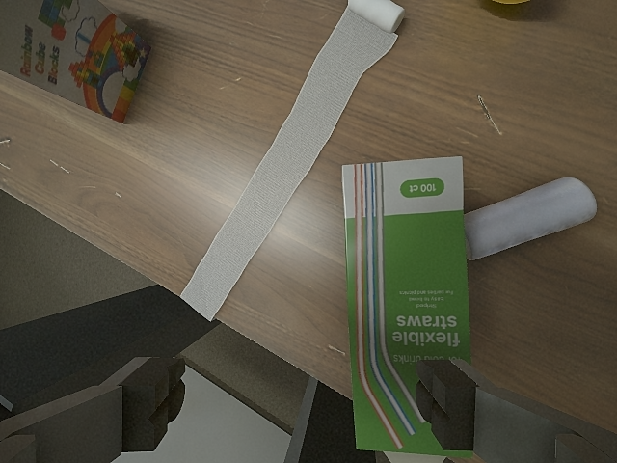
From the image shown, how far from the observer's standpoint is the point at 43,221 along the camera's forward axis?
54.76 inches

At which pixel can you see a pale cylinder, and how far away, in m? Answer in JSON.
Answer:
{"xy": [561, 208], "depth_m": 0.172}

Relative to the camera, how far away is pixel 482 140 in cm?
20.6

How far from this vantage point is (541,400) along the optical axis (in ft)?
0.663

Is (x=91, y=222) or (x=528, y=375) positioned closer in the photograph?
(x=528, y=375)

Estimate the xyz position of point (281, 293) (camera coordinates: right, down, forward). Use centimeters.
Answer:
(-2.6, 6.0, 24.1)

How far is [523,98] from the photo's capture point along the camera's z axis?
0.201 m

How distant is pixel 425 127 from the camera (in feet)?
0.703

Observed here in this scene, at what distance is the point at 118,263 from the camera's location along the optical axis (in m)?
1.306

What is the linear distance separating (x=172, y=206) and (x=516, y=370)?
1.135ft

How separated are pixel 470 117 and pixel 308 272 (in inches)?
7.55

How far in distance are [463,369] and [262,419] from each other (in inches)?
51.73

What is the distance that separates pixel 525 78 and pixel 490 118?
0.039m

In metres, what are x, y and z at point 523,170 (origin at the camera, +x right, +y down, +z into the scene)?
(0.172, -0.049, 0.201)

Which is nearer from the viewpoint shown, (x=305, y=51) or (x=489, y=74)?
(x=489, y=74)

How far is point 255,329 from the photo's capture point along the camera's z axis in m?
0.246

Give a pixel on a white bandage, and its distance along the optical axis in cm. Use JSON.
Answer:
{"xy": [362, 49], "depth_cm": 22.1}

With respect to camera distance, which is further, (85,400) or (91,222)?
(91,222)

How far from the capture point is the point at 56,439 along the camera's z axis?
0.177 feet
